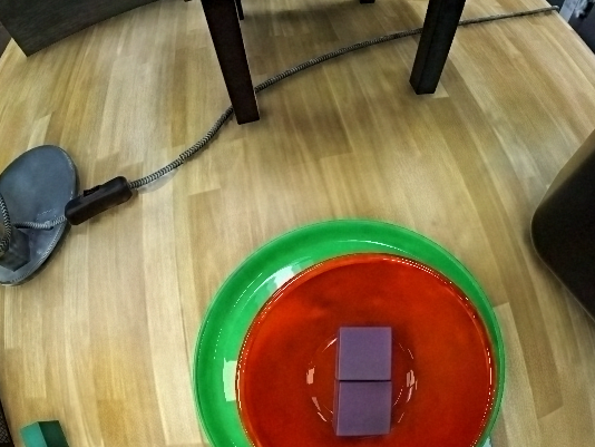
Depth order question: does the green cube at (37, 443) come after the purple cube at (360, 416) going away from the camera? yes
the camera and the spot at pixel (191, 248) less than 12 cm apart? no
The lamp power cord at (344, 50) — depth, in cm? 30.8 cm
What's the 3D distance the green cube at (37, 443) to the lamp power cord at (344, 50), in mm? 427 mm
